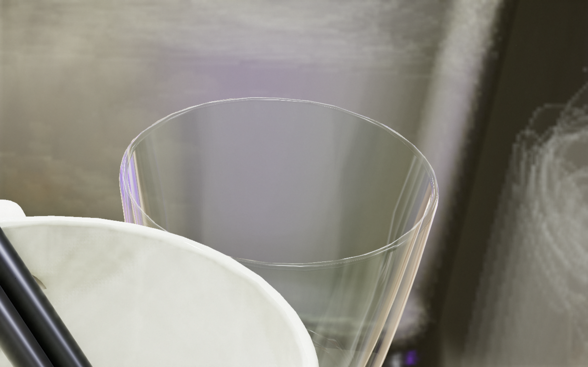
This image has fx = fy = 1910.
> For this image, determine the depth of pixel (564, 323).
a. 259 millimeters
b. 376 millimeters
b.
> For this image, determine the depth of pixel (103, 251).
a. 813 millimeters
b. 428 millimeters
b.
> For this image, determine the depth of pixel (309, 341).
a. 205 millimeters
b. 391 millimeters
b.
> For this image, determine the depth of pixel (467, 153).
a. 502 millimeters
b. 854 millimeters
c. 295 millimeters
a.
